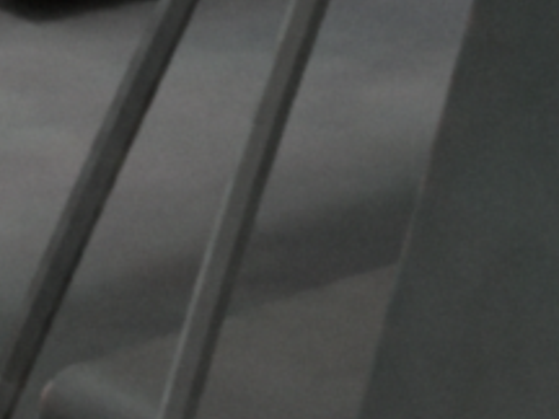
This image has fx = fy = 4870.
<question>If you measured straight from the spot at (430, 47) to the spot at (260, 324) with a ruler, what would you get?</question>
<answer>9.9 cm or so.</answer>
<question>How far off is the spot at (430, 47) from whoever took this picture?</question>
<answer>Around 43.8 cm.</answer>
<question>How far do you reckon the spot at (190, 104) is from the spot at (524, 138)?</question>
<answer>roughly 13.2 cm</answer>
<question>Tell me the distance from the viewpoint to the spot at (524, 138).</question>
<answer>The depth is 29.9 cm.</answer>
<question>Tell me how far into the scene the spot at (467, 399) sits, measured from the camera.</question>
<answer>Depth: 30.0 cm.</answer>
